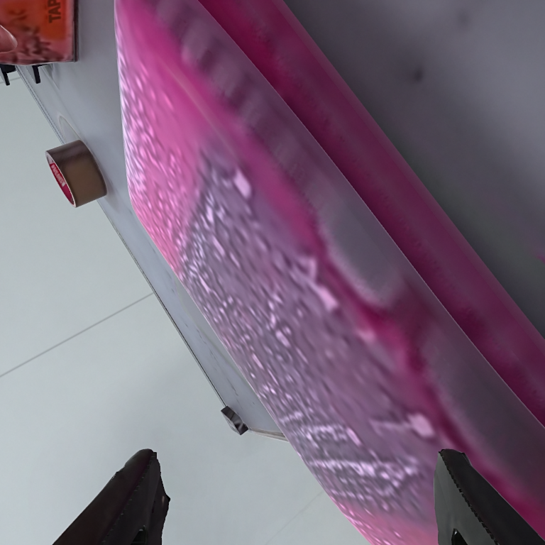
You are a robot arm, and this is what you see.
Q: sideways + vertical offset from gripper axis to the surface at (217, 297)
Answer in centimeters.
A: The in-plane displacement from the gripper axis to the surface at (217, 297) amounts to 4.2 cm to the left and 5.3 cm down.
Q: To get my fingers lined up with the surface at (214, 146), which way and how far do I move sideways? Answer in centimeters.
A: 3.1 cm to the left to line up with the surface at (214, 146).
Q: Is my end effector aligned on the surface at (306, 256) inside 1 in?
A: Yes
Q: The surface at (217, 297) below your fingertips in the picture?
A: No.
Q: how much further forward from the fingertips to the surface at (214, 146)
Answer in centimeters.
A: Something like 10.8 cm.
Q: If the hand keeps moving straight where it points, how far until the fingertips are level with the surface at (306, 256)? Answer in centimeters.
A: Approximately 7.6 cm.
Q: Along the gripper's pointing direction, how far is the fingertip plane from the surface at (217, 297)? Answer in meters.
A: About 0.150 m along the axis.
